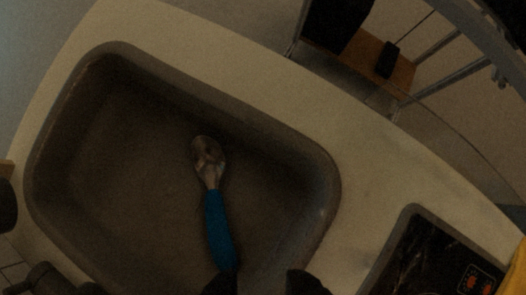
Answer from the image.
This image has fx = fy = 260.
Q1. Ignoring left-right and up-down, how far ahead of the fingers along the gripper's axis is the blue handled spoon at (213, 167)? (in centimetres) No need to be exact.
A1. About 9 centimeters.

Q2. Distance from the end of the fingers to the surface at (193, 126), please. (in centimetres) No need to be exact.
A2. About 16 centimeters.

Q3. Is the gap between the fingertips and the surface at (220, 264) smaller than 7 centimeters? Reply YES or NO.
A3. NO.

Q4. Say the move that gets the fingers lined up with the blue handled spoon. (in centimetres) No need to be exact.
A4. Left: 4 centimeters and up: 8 centimeters.

